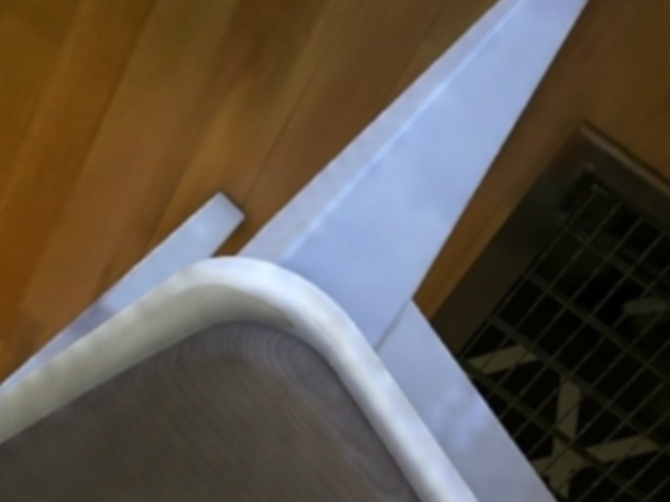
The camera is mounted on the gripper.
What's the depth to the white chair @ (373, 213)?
About 52.3cm.
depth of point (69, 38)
About 103.0cm.
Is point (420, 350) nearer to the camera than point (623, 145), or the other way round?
Point (420, 350).
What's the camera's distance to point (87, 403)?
About 48.2cm.
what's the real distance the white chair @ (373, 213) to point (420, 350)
About 5.8cm.
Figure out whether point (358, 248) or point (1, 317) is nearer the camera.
Point (358, 248).
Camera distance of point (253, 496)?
About 46.1cm.
